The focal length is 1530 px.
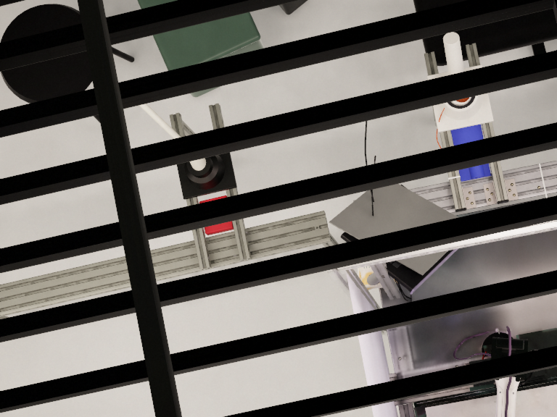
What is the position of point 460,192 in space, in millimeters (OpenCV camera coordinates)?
(515, -44, 4322)

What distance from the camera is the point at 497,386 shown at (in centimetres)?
383.3

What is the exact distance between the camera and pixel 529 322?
4.26 meters

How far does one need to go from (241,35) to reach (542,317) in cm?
139.1

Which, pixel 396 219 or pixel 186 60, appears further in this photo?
pixel 186 60

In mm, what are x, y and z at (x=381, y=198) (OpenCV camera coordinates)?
(267, -26, 3973)

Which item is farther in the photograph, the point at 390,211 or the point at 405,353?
the point at 405,353

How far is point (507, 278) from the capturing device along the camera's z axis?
4.29 meters

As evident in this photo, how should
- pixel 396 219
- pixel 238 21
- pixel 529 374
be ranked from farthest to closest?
pixel 238 21, pixel 529 374, pixel 396 219

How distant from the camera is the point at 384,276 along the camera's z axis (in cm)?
383.9

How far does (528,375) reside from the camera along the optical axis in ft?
13.87

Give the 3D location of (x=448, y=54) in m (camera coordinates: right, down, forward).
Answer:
(0.459, -0.416, 4.119)

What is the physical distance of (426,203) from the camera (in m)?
4.03

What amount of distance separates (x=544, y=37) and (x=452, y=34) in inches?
23.60

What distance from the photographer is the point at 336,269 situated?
3443mm

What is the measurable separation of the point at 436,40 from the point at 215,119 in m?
0.72

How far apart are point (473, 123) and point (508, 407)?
89.3 cm

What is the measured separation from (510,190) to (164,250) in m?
1.02

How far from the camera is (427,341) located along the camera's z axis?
429.2 centimetres

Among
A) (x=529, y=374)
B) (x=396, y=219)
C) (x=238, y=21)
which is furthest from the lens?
(x=238, y=21)

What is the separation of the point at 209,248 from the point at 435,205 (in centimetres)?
74.9

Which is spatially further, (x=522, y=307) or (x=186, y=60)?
(x=186, y=60)

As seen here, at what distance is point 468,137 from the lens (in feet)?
14.34
